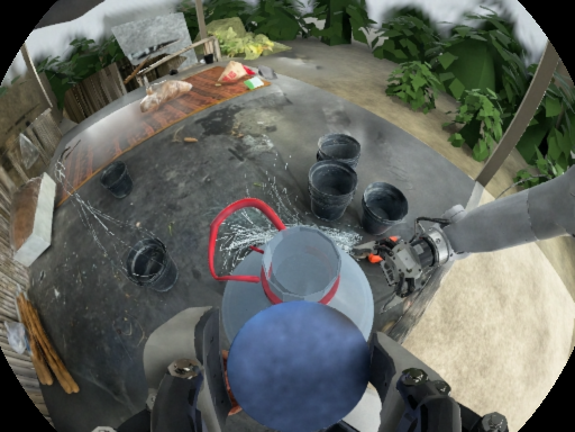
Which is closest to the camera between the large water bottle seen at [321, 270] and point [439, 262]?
The large water bottle seen at [321, 270]
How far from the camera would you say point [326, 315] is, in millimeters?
89 mm
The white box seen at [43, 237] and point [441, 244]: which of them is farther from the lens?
The white box seen at [43, 237]
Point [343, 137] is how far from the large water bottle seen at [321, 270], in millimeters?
685 mm
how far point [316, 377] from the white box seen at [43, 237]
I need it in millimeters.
1347 mm
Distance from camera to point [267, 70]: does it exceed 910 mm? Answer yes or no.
Yes
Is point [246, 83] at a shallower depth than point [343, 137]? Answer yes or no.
No
